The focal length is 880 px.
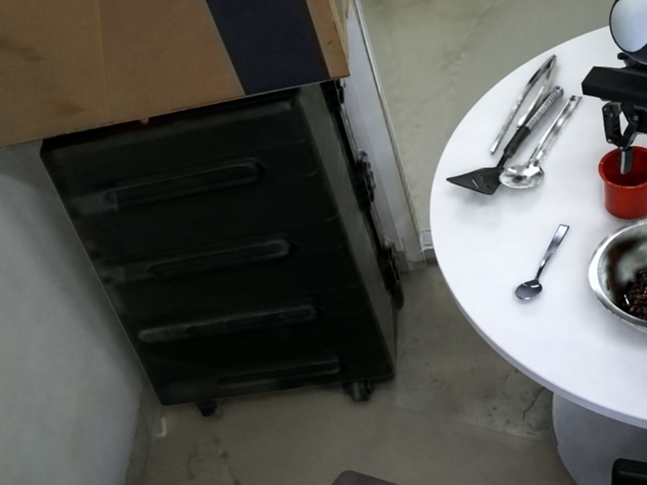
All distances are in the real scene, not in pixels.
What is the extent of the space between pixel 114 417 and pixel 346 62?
1.071m

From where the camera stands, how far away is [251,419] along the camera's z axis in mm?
2202

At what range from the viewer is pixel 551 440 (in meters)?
1.959

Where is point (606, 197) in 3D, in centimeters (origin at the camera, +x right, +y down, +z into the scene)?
(44.2, -7.1, 138.2)

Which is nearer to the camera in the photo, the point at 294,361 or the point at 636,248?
the point at 636,248

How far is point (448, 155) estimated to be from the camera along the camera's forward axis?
62.45 inches

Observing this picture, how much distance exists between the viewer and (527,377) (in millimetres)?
2079

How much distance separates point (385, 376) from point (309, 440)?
246mm

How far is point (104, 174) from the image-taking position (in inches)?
63.75

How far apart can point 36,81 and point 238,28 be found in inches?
14.58

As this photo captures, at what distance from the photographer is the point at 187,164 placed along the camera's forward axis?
160.3 cm

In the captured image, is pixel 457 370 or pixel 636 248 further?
pixel 457 370

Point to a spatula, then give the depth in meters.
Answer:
(466,180), 1.478 meters

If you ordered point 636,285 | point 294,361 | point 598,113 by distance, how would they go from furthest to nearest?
point 294,361 → point 598,113 → point 636,285

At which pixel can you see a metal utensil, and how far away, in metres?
[525, 178], 1.497 metres

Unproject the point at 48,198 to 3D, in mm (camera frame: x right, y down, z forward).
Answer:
(-606, -97, 1924)

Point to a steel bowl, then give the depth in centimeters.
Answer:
(638, 239), 128.7 centimeters

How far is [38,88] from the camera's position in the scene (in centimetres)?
150.7

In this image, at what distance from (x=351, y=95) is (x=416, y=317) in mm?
641

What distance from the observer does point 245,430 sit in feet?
7.164
